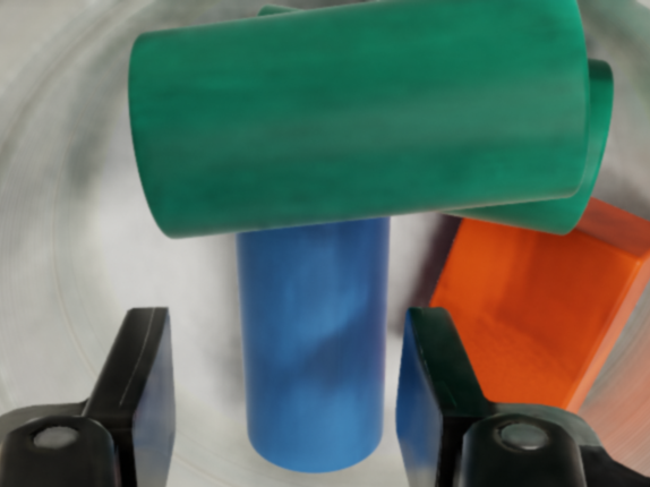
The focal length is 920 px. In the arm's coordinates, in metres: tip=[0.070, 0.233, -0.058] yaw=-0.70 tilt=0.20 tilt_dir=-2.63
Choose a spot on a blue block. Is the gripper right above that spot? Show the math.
Blue block: at (291, 319)
Going straight down, the gripper lands at: (296, 270)
Gap right in the picture ≈ -0.001 m
Gap up in the picture ≈ -0.010 m
Picture right, in the arm's axes = (cos(yaw), sin(yaw)) = (cos(-0.70), sin(-0.70)) = (0.765, -0.644)
Picture up, in the arm's axes = (-sin(yaw), cos(yaw)) = (0.644, 0.765)
Move = gap right · picture right + gap up · picture up = -0.001 · (0.765, -0.644) + (-0.010) · (0.644, 0.765) = (-0.007, -0.007) m
New position = tip + move = (0.070, 0.233) + (-0.007, -0.007) = (0.063, 0.226) m
Length of the move = √((-0.007)² + (-0.007)²) = 0.010 m
Lined up (within 0.02 m)? 0.010 < 0.02, so yes
